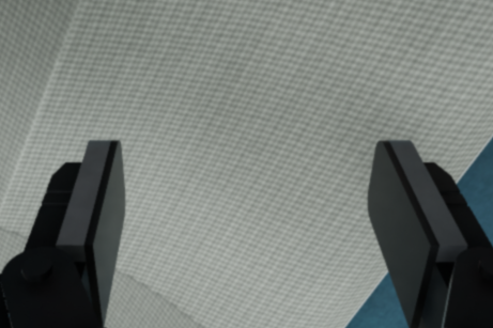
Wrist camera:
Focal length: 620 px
**How far in the gripper's pointing direction does the spot at (294, 34) lie beyond the fingertips?
1: 18.5 cm 2: 8.6 cm 3: 39.7 cm 4: 85.2 cm**
2

**Fingertips to the spot at (129, 301), what's the distance?
1: 15.7 cm 2: 23.8 cm**
1

**Tell me which way, left or right, the TCP should go for the spot at (294, 34).
1: left 2: right**
2

